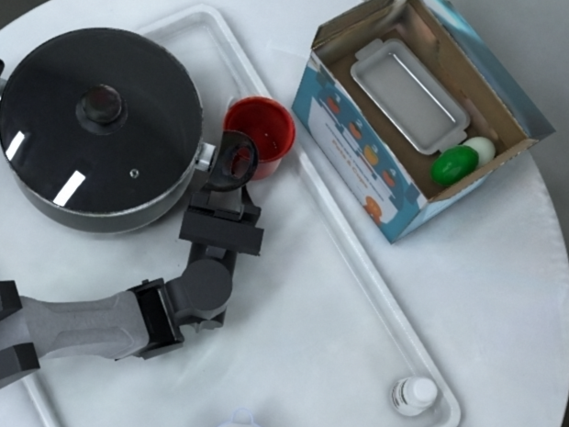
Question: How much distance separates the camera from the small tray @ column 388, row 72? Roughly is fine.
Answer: 119cm.

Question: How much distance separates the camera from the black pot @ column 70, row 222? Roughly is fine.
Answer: 108cm.

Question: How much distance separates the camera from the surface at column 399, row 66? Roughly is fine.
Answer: 120cm.

